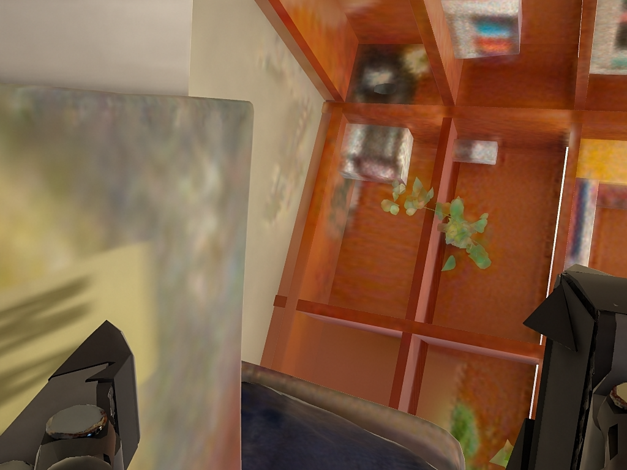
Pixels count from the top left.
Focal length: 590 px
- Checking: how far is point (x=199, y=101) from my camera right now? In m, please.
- I'd estimate 0.193m.
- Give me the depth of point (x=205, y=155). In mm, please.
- Roughly 201mm from the viewpoint.
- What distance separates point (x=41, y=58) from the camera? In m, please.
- About 0.160m from the camera.
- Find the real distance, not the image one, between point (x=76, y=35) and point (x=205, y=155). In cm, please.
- roughly 5.4cm
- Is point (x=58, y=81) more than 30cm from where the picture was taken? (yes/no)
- No.
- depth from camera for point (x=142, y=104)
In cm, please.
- Looks like 16.9cm.
